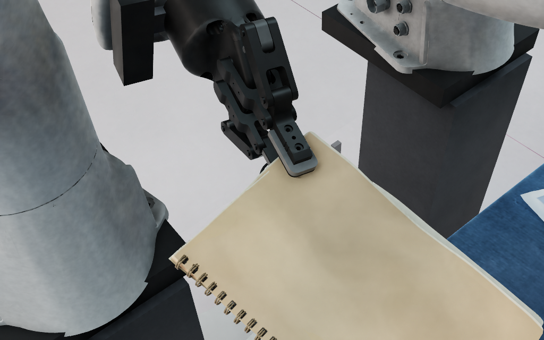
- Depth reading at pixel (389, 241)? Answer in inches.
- roughly 16.1 inches
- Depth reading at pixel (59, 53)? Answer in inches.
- roughly 14.3 inches
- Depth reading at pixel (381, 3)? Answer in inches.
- roughly 27.4 inches
